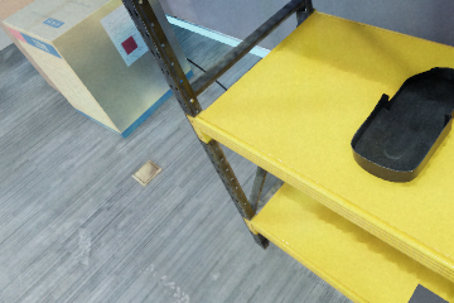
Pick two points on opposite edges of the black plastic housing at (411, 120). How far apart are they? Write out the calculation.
Real size ≈ 15.5 cm
Endpoints: (380, 98), (441, 142)
Size in the image = √((441 - 380)² + (142 - 98)²) = 75 px
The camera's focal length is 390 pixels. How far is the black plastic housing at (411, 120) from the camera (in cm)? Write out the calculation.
Distance = focal length · real size / size in the image = 390 · 15.5 / 75 = 80.6 cm
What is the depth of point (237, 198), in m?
1.214
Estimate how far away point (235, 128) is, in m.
0.885
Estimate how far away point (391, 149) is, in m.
0.752
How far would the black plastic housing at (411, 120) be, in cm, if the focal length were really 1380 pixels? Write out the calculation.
Distance = focal length · real size / size in the image = 1380 · 15.5 / 75 = 285.2 cm
